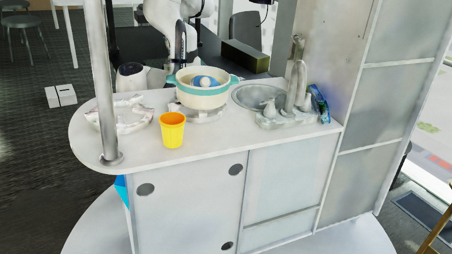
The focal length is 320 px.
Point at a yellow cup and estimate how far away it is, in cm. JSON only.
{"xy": [171, 135], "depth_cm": 61.4}
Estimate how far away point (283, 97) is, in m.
0.907
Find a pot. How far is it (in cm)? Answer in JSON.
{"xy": [196, 94], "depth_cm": 69.2}
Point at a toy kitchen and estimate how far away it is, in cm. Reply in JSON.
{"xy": [259, 186], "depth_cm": 76.5}
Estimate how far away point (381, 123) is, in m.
0.855
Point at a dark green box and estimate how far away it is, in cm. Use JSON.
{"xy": [232, 52], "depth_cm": 183.8}
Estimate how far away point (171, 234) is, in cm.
71.9
